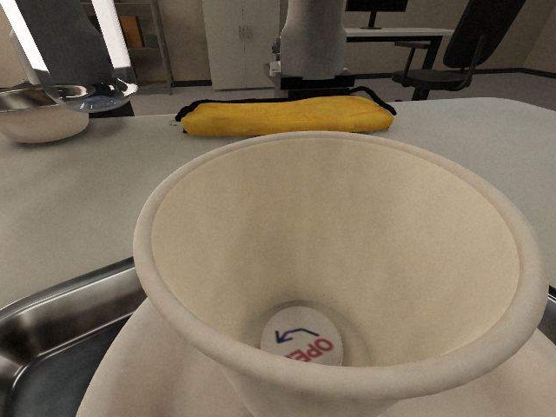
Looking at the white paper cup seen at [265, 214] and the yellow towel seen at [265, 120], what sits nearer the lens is the white paper cup.
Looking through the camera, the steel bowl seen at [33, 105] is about 13.5 inches away.
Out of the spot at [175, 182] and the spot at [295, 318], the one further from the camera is the spot at [295, 318].
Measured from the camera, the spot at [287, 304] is 4.8 inches away.
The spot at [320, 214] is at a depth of 3.8 inches.
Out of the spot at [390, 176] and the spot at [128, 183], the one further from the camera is the spot at [128, 183].
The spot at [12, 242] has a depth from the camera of 6.7 inches.
